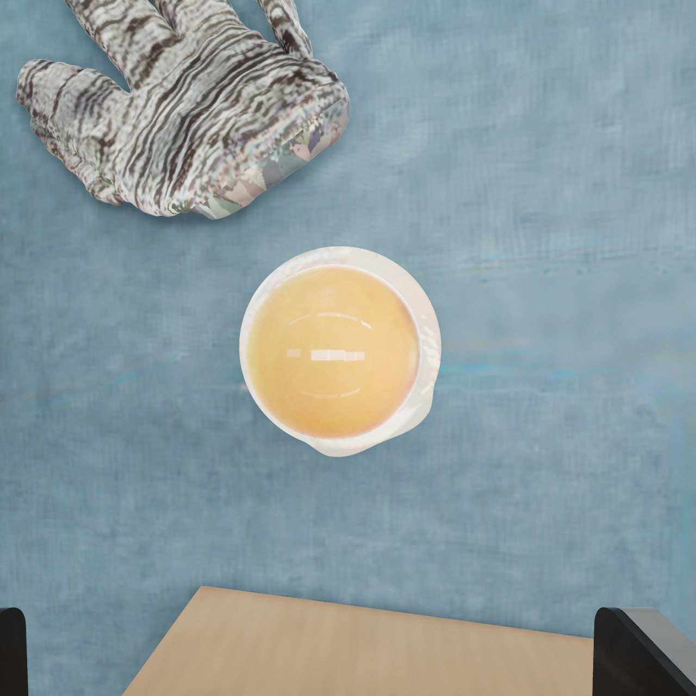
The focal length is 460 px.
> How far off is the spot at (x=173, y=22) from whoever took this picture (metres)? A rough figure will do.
Roughly 0.20 metres.
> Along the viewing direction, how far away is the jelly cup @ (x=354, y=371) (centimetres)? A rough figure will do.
Its depth is about 15 centimetres.
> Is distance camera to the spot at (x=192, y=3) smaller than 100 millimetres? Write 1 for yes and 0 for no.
0
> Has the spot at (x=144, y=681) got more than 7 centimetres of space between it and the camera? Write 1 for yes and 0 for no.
1
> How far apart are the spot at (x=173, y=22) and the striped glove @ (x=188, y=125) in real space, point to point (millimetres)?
Roughly 57 millimetres in a straight line.
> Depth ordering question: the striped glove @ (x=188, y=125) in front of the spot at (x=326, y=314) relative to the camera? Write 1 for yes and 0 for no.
0
